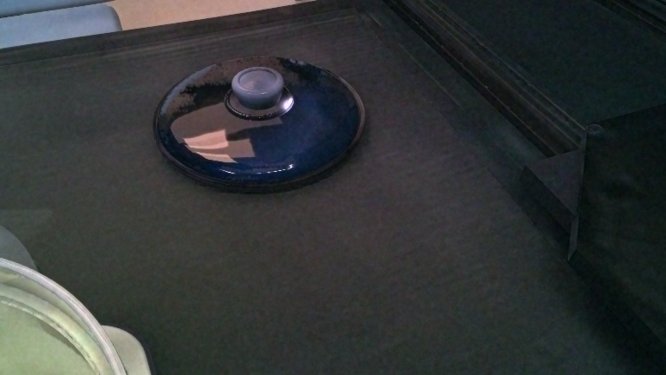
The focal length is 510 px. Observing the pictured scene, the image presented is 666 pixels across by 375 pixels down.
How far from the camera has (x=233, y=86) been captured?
264mm

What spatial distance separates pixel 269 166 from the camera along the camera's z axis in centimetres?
24.6

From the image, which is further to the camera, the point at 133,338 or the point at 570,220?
the point at 570,220

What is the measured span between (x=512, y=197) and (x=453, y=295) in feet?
0.234

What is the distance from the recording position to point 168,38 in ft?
1.155

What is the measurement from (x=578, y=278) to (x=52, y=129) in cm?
27.6

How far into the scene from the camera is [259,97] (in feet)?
0.851

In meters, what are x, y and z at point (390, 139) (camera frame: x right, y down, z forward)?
(0.032, -0.027, 0.281)

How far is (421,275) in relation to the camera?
218mm

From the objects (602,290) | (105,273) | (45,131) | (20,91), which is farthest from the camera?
(20,91)

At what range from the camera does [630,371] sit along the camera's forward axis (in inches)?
7.45

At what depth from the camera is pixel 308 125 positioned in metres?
0.264

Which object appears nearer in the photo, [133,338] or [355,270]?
[133,338]

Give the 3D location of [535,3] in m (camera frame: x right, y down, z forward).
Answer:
(0.165, -0.150, 0.411)

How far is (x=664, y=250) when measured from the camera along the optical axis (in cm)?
19.5

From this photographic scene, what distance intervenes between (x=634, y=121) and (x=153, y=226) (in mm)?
240

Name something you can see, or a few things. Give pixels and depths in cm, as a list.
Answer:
- dark round kitchenware [272,124]: 26.2 cm

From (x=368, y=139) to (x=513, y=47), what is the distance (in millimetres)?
153
